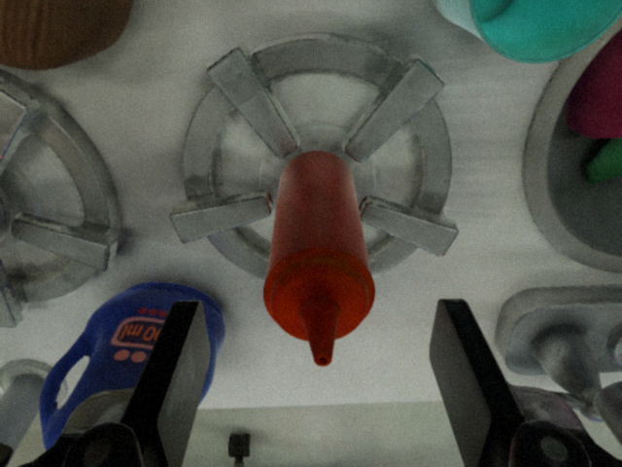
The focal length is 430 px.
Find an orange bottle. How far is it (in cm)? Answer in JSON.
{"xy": [310, 288], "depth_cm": 12.5}
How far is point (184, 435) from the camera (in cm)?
9.8
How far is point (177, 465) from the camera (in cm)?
9.3
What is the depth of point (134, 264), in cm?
24.9
